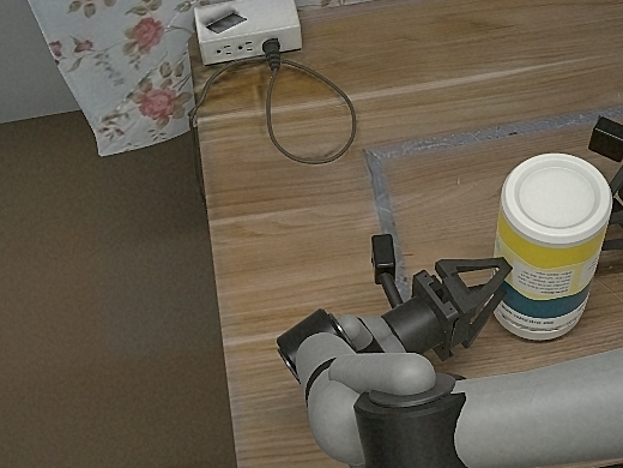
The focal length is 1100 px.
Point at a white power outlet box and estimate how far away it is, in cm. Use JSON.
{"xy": [252, 16], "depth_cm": 150.6}
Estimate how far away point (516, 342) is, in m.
1.268
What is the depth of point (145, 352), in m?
2.299
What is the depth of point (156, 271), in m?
2.401
